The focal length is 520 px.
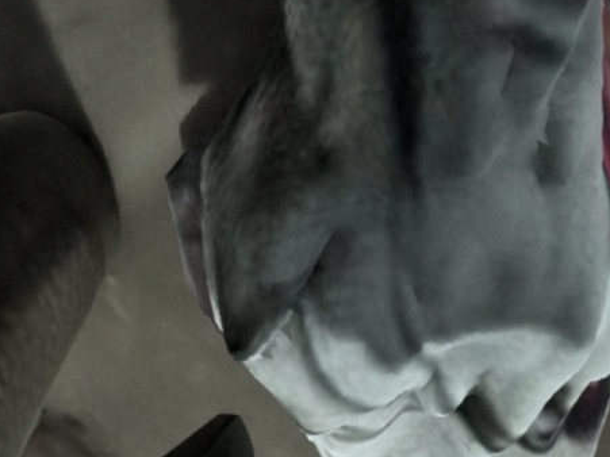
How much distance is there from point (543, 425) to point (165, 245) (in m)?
0.180

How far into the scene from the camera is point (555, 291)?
0.342 feet

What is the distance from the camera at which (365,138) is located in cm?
9.7

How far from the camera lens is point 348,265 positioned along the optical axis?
110 millimetres

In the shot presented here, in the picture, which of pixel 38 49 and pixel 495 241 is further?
pixel 38 49

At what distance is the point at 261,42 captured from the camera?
0.191m

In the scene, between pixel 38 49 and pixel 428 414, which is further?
pixel 38 49

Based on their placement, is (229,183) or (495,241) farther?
(229,183)

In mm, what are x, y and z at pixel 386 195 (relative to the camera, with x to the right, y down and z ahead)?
(16, -6, 101)

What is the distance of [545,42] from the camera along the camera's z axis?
70 millimetres

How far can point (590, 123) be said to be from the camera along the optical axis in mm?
102

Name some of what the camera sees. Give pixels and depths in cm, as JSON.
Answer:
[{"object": "pale grey rag", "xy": [365, 158], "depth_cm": 9.8}]

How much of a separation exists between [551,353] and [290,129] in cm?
7.7

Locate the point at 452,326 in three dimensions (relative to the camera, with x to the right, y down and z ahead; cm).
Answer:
(3.2, 2.2, 11.0)

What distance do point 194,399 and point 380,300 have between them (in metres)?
0.215

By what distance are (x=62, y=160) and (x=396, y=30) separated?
0.168m

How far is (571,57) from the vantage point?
0.093 m

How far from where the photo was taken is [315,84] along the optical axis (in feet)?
0.345
